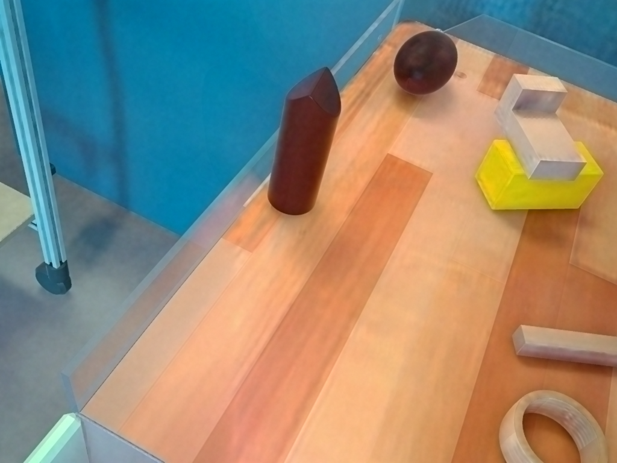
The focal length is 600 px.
[request] Tell me which of the wooden ring near column 567, row 417 and the dark brown egg near column 435, row 66 sits nearer to the lens. Tell me briefly.
[reply] The wooden ring, by the look of it.
[request] Find the depth of the light wooden stick near column 604, row 355. Give it in millimeters. Answer in a sentence.
[reply] It's roughly 284 mm from the lens.
[request] What's the camera depth reading for the plain wooden block near column 538, row 140, in millimeters? Answer in a sentence.
[reply] The camera is 329 mm from the plain wooden block near column 538, row 140.
[request] Figure out whether the dark reddish-brown post near column 301, row 175 or point column 419, row 175 is nearer the camera. Answer in a sentence.
[reply] The dark reddish-brown post near column 301, row 175 is closer to the camera.
[request] Not the pixel distance, the real one: how far is point column 419, row 175 from point column 585, row 267, in millimeters? Tell me briefly.
[reply] Straight line: 106 mm.
